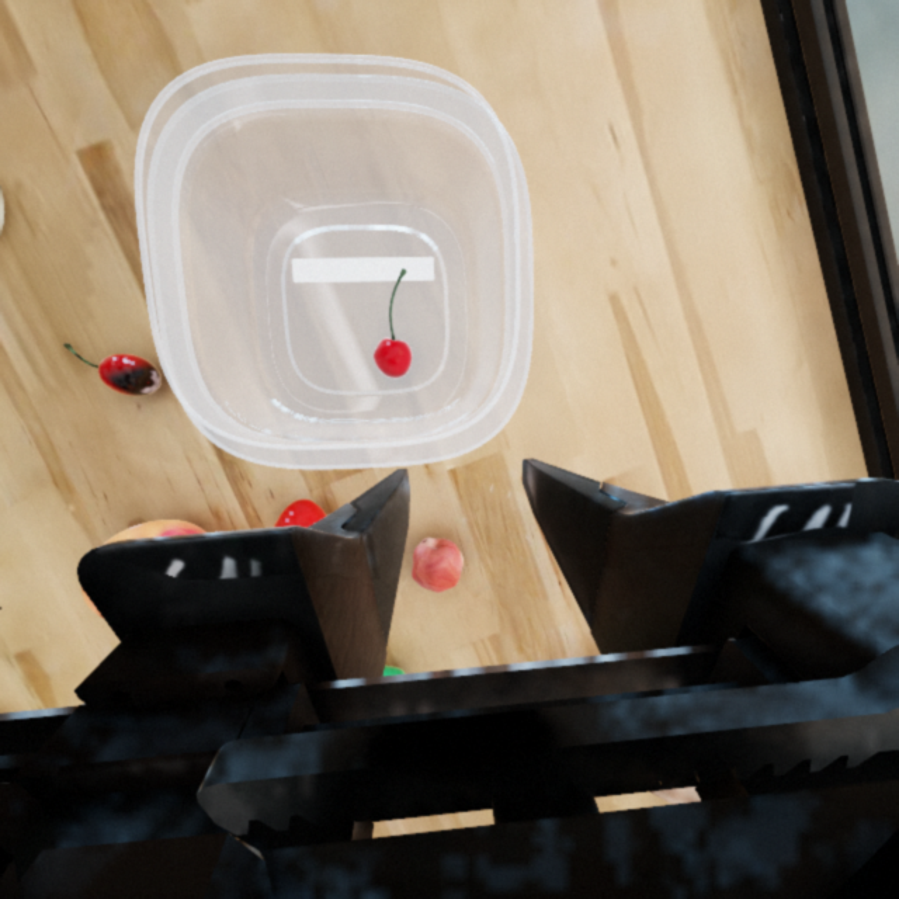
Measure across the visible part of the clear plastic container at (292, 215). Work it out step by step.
Actual size: about 17.3 cm
Edges: (142, 261), (533, 261)
Size in pixels = 533 - 142 = 391 px
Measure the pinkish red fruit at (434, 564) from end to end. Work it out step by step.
Actual size: about 2.9 cm
Edges: (413, 562), (461, 567)
Size in pixels = sqrt((461 - 413)^2 + (567 - 562)^2) = 48 px
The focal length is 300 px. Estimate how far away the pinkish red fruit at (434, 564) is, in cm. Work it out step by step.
Distance from the camera = focal length * actual size / size in pixels = 300 * 2.9 / 48 = 18.1 cm
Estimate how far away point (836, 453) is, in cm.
20.6
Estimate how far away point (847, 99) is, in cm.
16.9
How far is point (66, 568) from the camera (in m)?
0.191
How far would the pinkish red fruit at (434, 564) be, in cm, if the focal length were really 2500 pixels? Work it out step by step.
Distance from the camera = focal length * actual size / size in pixels = 2500 * 2.9 / 48 = 151.0 cm
